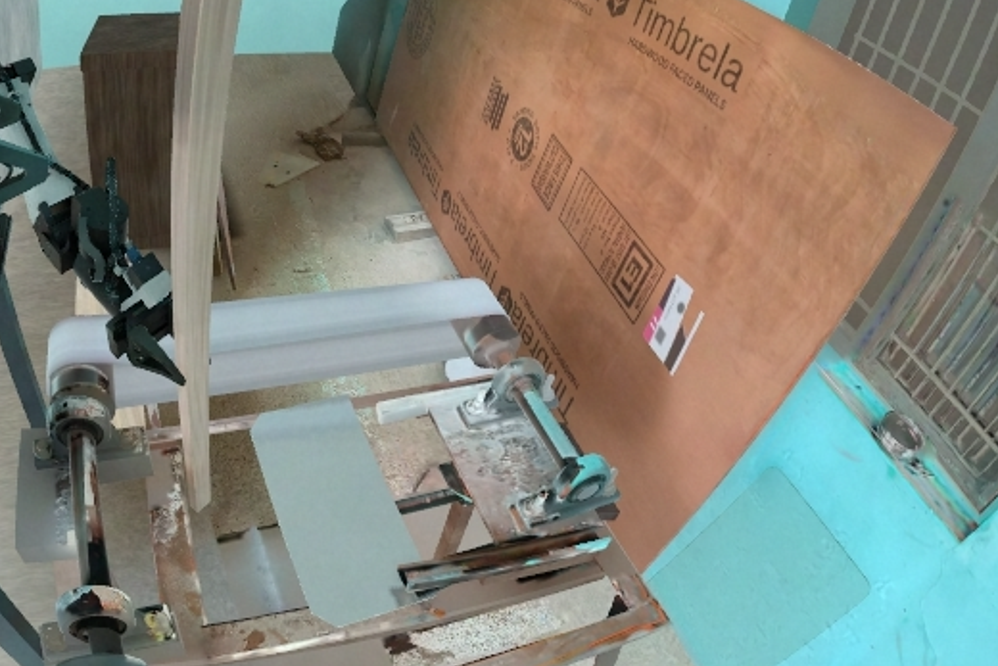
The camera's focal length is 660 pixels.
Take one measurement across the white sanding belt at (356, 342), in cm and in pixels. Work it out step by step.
Physical size ~ 14.0 cm
Edges: (349, 289), (361, 373)
Size in the image = sqrt((361 - 349)**2 + (373 - 289)**2) = 85 px
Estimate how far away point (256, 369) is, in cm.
101.4
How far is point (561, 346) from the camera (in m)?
1.91
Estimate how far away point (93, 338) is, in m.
0.84
